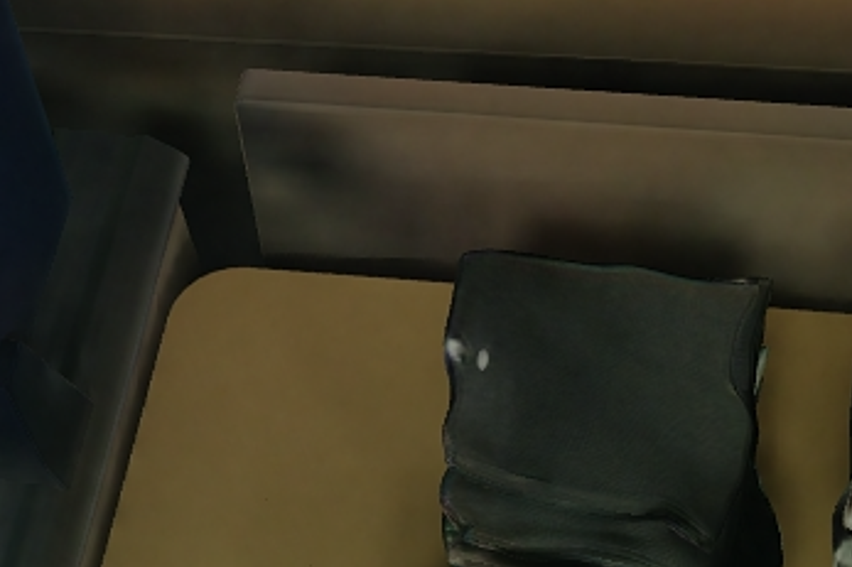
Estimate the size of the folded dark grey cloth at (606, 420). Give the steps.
Actual span ≈ 14.4 cm
Edges: (449, 402), (750, 438)
Span in pixels = √((750 - 449)² + (438 - 402)²) = 303 px
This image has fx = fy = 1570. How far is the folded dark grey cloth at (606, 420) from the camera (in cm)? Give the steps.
Depth = focal length × actual span / span in pixels = 1570 × 14.4 / 303 = 74.6 cm
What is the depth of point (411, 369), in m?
0.897
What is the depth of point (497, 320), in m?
0.771
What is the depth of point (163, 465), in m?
0.880
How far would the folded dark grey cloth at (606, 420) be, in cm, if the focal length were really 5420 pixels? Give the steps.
Depth = focal length × actual span / span in pixels = 5420 × 14.4 / 303 = 257.6 cm
